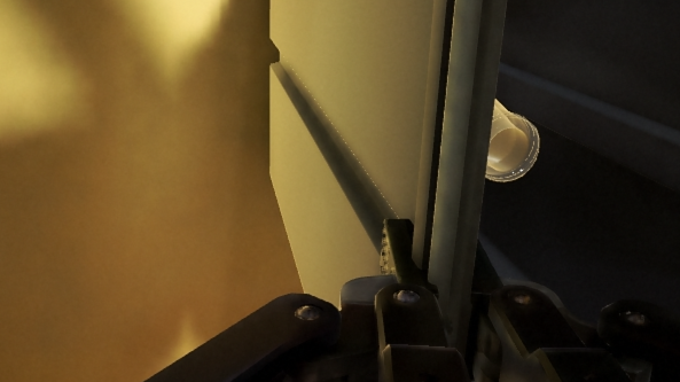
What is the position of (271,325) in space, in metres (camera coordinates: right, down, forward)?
(-0.012, 0.023, 0.114)

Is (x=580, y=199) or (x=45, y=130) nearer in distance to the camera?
(x=580, y=199)

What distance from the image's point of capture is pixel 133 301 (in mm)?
531

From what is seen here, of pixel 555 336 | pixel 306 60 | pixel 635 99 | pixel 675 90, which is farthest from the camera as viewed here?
pixel 306 60

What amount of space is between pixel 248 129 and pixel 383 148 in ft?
1.100

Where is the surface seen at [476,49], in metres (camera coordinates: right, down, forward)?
(0.024, -0.025, 0.120)

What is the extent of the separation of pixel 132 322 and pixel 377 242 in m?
0.391

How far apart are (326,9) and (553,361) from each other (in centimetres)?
18.8

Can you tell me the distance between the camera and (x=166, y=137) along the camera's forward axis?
0.496m

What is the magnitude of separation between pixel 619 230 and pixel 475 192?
196 millimetres

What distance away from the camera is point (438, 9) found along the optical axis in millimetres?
125

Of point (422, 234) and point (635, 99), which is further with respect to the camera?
point (635, 99)

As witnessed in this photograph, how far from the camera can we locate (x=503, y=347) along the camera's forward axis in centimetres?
11.9

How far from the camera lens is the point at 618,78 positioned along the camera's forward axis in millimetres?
291

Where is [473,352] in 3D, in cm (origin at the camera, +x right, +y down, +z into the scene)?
(2.7, 3.3, 13.9)

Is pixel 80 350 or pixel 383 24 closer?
pixel 383 24

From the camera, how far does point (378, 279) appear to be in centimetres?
14.3

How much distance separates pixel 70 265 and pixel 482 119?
1.497ft

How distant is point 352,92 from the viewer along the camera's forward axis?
0.724ft

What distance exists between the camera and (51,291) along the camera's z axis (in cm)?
51.2

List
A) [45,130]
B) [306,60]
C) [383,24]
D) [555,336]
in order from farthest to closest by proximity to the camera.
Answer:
[45,130], [306,60], [383,24], [555,336]

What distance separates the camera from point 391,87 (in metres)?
0.177

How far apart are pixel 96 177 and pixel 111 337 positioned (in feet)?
0.443
